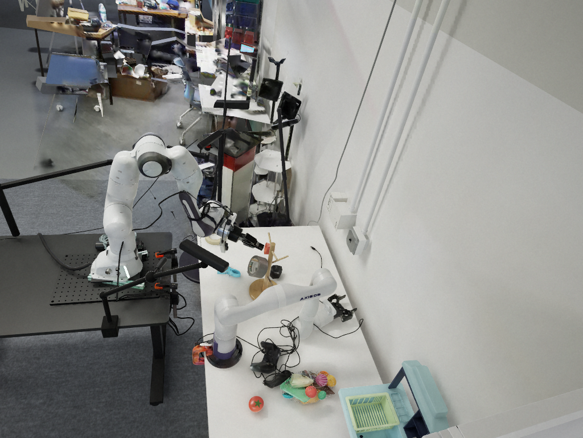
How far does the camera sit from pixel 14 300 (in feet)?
5.497

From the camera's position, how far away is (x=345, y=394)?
153.7 centimetres

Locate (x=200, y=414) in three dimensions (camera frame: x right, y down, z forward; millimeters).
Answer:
(-514, 1108, 2188)

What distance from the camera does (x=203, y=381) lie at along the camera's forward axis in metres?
2.337

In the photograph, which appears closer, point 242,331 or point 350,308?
point 242,331

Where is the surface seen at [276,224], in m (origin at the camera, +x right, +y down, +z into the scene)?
(-0.108, 0.045, 2.875)

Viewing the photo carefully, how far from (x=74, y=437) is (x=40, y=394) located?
33.4 cm

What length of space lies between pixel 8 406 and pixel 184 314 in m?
1.039

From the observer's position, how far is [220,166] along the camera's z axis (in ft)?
7.615

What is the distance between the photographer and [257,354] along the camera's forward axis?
67.85 inches

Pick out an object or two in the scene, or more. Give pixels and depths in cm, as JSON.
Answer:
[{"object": "wooden stand", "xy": [257, 288], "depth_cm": 198.7}, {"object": "toy dish rack", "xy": [385, 406], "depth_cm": 156.3}, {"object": "grey tape roll", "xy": [257, 271], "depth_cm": 180.0}]

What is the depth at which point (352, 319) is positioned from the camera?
6.408 feet

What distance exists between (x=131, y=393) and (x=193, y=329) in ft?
1.720

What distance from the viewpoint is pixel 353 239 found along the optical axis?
6.179 feet

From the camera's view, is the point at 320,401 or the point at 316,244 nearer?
the point at 320,401

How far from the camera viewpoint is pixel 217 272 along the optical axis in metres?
2.031

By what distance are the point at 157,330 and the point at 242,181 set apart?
124.7cm

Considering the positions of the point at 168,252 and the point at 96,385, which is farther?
the point at 96,385
